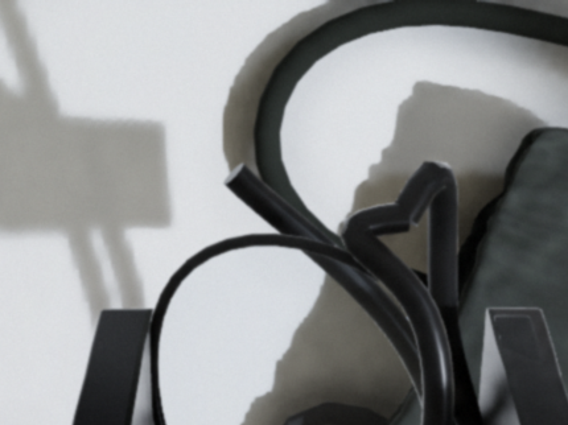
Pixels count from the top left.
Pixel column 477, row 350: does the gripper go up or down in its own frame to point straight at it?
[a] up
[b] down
b
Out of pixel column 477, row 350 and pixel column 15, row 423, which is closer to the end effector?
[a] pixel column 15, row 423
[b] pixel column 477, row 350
b
